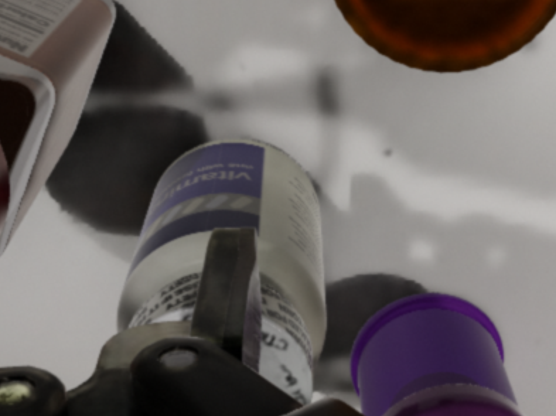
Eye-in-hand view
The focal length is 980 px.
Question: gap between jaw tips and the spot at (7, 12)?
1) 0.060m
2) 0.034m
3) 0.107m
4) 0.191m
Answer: 3) 0.107m

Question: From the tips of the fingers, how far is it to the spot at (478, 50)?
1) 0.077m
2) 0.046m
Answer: 2) 0.046m

